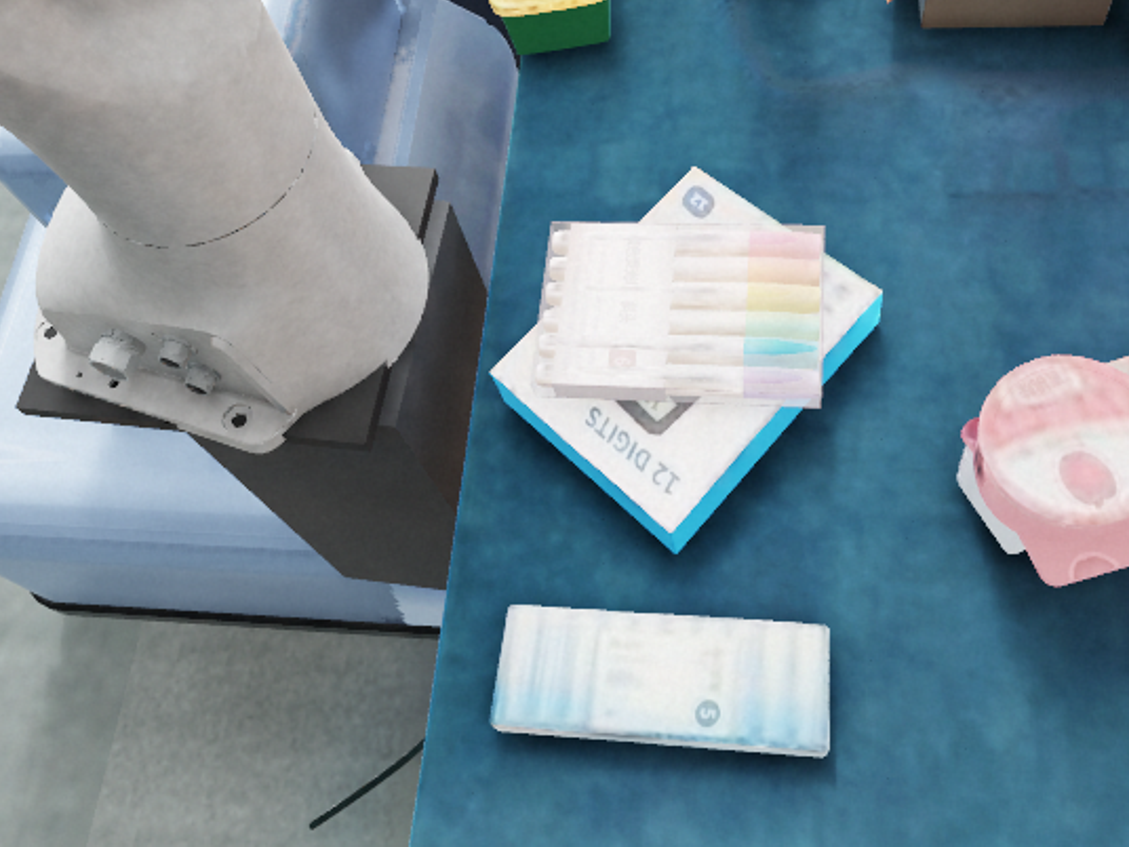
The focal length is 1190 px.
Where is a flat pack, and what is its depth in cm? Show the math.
Pixel: (691, 690)
Endpoints: (499, 665), (827, 691)
Span in pixels = √((827 - 499)² + (691 - 665)²) = 329 px
True span ≈ 14.4 cm
Depth = focal length × true span / span in pixels = 1190 × 14.4 / 329 = 52.1 cm
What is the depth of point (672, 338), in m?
0.562
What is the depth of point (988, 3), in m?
0.659
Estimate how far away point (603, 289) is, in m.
0.580
